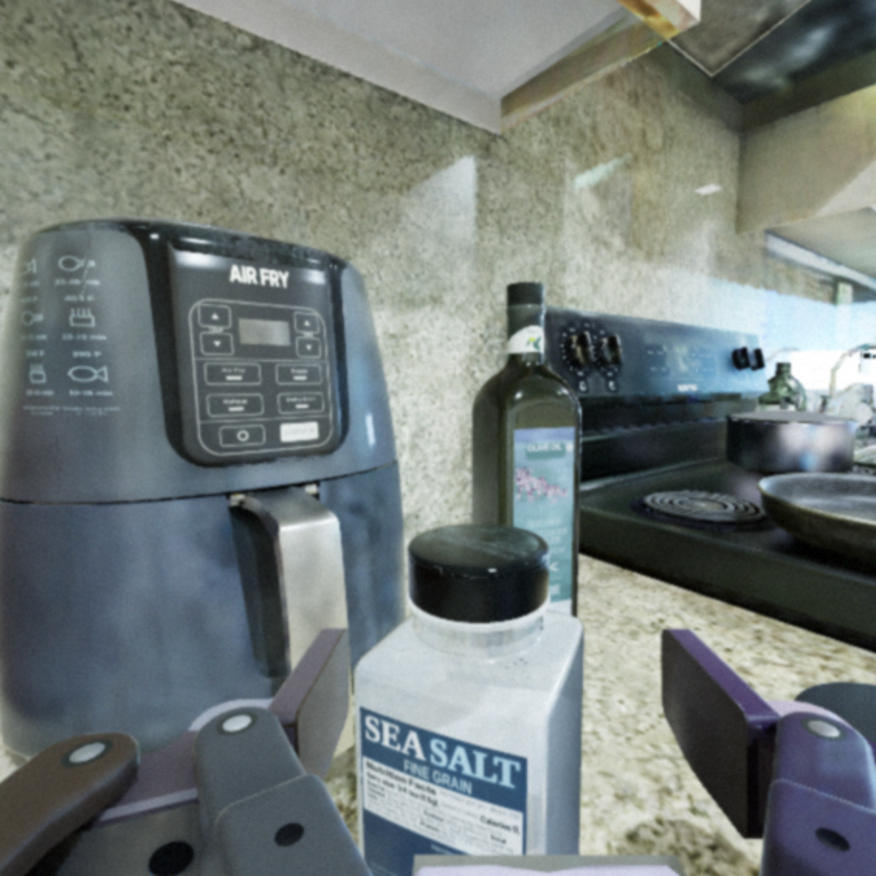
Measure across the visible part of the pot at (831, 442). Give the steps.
Actual size ≈ 8.8 cm
Edges: (790, 472), (792, 423)
Size in the image = √((792 − 790)² + (472 − 423)²) = 49 px
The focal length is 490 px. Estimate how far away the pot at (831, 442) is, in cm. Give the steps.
Depth = focal length × actual size ÷ size in the image = 490 × 8.8 ÷ 49 = 88.0 cm
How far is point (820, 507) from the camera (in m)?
0.633
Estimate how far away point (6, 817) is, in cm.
5.8
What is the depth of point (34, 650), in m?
0.252
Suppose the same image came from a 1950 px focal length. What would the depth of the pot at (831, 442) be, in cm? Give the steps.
Depth = focal length × actual size ÷ size in the image = 1950 × 8.8 ÷ 49 = 350.2 cm
